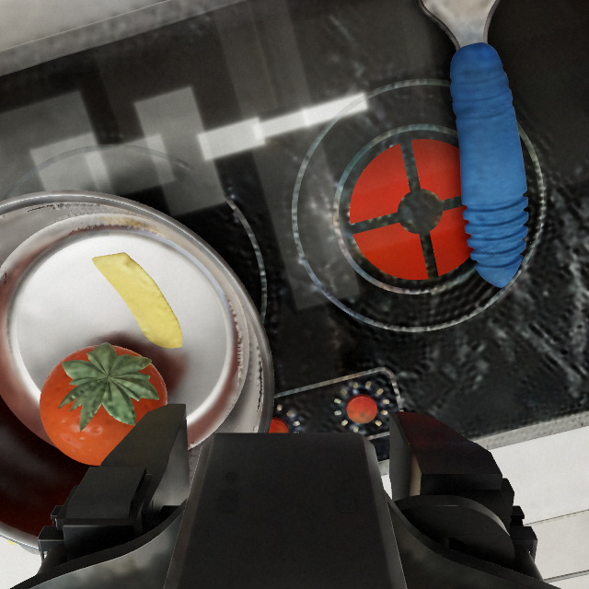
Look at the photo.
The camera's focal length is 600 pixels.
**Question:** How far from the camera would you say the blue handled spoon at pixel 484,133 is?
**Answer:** 195mm.

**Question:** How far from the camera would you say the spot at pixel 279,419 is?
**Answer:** 238mm.

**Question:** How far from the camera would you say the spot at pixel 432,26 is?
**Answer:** 201mm.

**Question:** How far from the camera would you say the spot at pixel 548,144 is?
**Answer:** 211mm.

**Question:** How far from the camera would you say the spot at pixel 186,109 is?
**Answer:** 208mm.

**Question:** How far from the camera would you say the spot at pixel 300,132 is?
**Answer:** 210mm.

